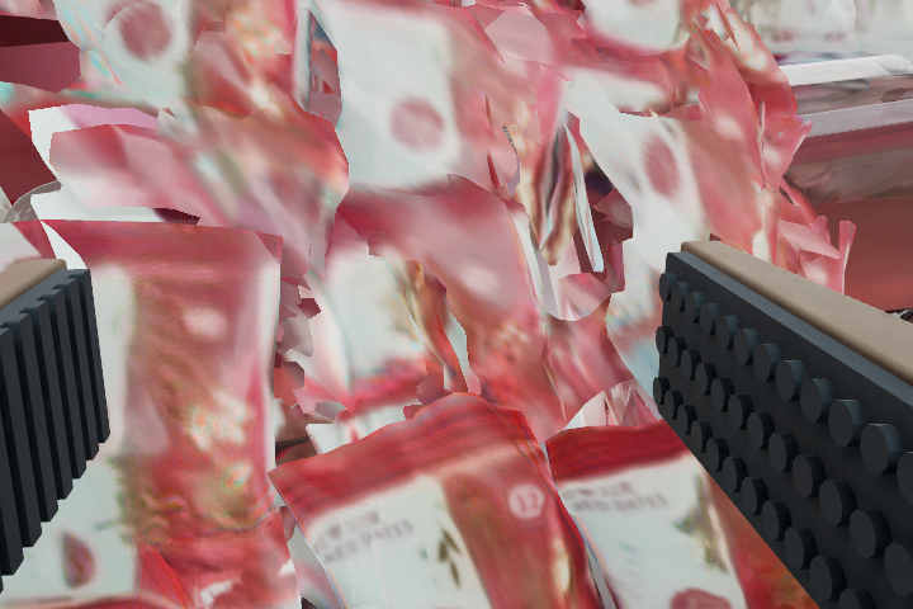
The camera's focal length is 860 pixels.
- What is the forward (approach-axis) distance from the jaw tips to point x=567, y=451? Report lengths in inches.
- 1.2 in
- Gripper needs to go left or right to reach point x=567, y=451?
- Right
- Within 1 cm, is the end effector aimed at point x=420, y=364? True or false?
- False
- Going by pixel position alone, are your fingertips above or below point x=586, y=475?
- Above
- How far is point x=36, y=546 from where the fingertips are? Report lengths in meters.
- 0.072 m
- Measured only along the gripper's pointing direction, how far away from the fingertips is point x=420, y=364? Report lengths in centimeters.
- 4.7 cm
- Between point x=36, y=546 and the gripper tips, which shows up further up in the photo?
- The gripper tips
